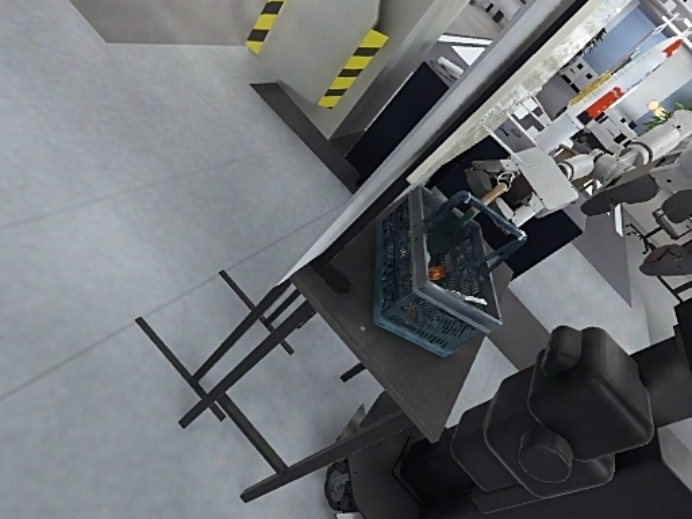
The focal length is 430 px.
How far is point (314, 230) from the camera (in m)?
2.284
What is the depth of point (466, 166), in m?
2.274
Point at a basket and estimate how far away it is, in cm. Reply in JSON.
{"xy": [392, 311], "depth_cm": 81.8}
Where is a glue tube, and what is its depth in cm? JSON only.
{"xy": [594, 104], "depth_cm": 54.9}
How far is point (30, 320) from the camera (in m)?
1.269
